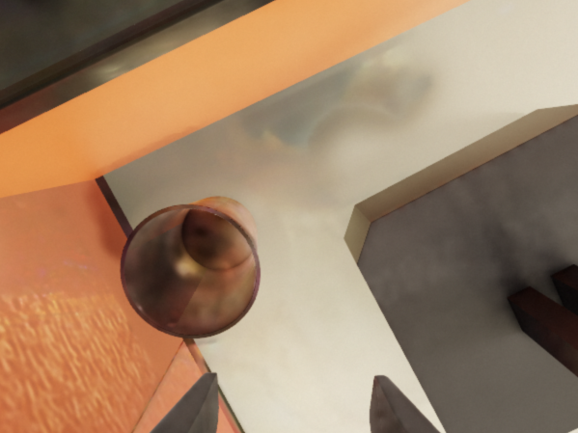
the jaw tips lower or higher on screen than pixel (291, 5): lower
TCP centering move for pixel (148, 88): left by 14.7 centimetres, up by 4.6 centimetres
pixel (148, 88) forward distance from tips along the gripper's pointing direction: 34.1 centimetres
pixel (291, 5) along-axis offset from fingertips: 31.7 centimetres
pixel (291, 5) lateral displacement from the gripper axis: left by 0.2 centimetres
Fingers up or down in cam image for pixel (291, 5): up
